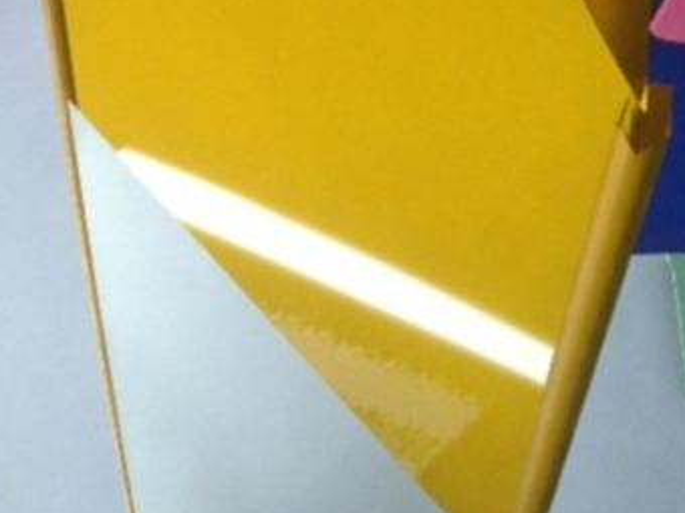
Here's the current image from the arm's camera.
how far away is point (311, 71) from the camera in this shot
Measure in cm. About 2.5 cm.
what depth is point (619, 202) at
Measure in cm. 1.8 cm.
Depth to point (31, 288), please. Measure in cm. Depth: 95.8 cm.
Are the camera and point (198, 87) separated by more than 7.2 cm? No
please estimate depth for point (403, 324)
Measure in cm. Around 2.7 cm.
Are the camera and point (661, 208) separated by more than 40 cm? Yes
